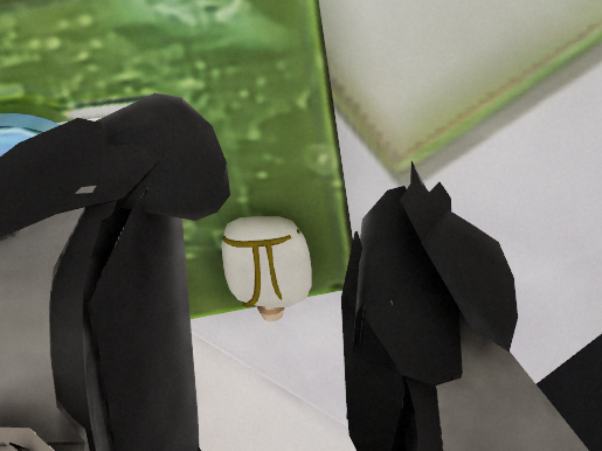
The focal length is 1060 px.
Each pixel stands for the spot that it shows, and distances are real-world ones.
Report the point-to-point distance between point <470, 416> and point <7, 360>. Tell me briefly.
Roughly 4.4cm.
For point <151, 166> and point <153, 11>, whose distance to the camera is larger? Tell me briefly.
Looks like point <153, 11>.
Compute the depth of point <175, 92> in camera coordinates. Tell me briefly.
Somewhere near 15.9cm.
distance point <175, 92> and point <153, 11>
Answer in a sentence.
The distance is about 1.3cm.
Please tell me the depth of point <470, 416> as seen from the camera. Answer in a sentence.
I'd say 10.1cm.
